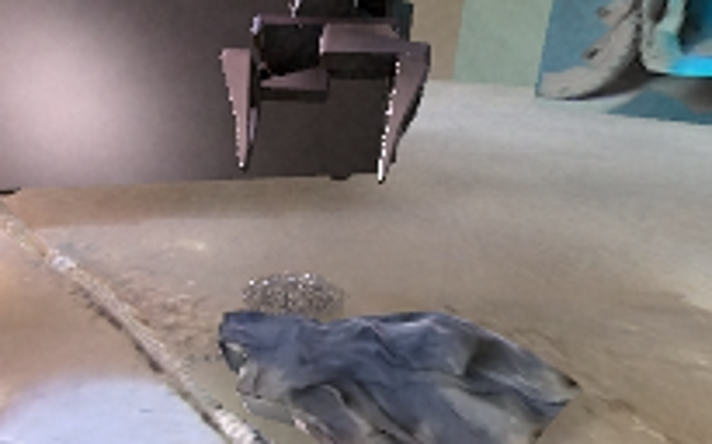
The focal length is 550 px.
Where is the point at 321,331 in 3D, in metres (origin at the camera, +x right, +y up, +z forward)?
(-0.030, -0.075, 0.377)

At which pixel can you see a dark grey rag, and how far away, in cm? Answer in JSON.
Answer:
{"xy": [467, 421], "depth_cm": 31.9}

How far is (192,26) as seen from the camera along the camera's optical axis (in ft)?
1.923

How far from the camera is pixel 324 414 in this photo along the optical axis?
11.72 inches

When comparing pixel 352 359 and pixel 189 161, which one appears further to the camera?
pixel 189 161

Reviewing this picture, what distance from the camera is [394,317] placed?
40.2 cm

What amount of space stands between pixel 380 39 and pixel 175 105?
311 mm

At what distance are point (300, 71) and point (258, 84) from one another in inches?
1.48

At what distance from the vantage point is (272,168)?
67.7 centimetres

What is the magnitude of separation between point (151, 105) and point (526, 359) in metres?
0.453

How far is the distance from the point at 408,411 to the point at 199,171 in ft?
1.392

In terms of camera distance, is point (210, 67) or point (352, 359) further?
point (210, 67)

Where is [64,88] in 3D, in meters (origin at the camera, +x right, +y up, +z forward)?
(-0.316, 0.143, 0.544)

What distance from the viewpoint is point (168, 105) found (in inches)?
23.57

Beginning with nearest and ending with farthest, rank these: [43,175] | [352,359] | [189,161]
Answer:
[352,359]
[43,175]
[189,161]

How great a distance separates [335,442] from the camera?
281 millimetres

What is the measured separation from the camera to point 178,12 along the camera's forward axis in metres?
0.576

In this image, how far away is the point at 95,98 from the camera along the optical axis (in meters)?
0.561
